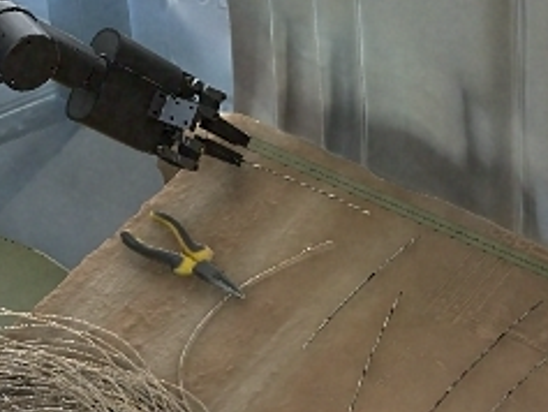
How far away does the spot at pixel x=509, y=285 sit from the point where this was shot? Give it in metres. Just the number.
Answer:
2.58
If I'm looking through this camera, how far away is the spot at pixel x=95, y=75? Give it in metres. Just the number.
Answer:
2.57
What is the depth value of the spot at pixel x=91, y=258? Give it in metres. Just the number.
Answer:
2.65
I'm wondering how far the spot at pixel x=91, y=258 is from the spot at pixel x=86, y=369. Give it in metres. Just the number.
Answer:
0.17
what depth is the spot at pixel x=86, y=369 at
Give it in metres. Just the number.
Answer:
2.52
